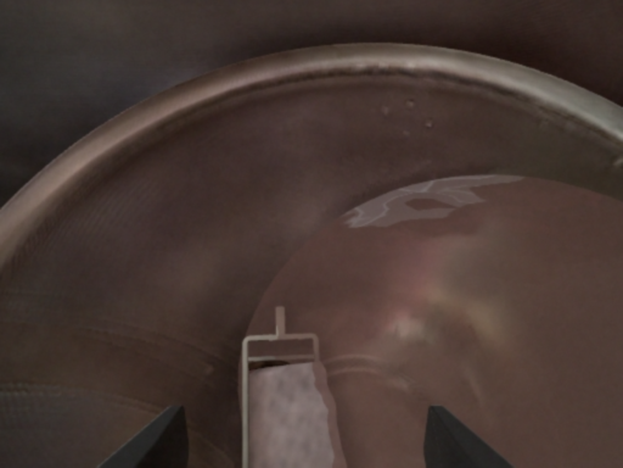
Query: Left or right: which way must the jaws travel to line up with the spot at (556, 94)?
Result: right
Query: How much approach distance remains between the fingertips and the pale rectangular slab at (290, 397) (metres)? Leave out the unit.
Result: 0.062
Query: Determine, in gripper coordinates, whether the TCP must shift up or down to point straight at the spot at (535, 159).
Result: up
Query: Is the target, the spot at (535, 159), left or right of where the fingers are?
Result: right
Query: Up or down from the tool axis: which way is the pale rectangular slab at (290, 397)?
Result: down
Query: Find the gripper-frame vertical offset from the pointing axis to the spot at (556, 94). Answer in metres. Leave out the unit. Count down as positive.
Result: -0.066
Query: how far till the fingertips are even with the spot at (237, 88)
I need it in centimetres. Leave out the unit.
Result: 7.8
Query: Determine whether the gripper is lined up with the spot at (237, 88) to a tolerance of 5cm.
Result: No
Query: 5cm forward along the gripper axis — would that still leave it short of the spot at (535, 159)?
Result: Yes
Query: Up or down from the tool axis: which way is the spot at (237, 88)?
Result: up
